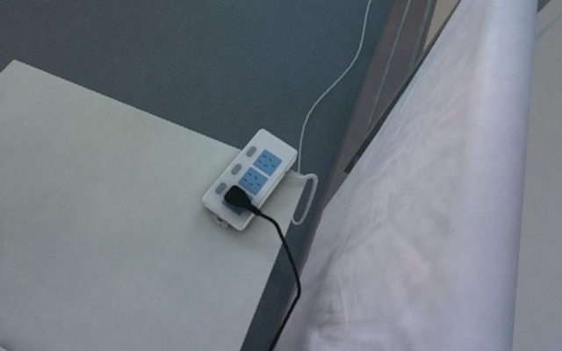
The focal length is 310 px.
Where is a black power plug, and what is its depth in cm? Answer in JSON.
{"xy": [239, 198], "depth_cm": 47.2}
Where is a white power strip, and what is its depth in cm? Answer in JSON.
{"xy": [255, 169], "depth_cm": 51.6}
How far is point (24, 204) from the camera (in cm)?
49.1
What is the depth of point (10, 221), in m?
0.480
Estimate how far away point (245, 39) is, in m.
1.640
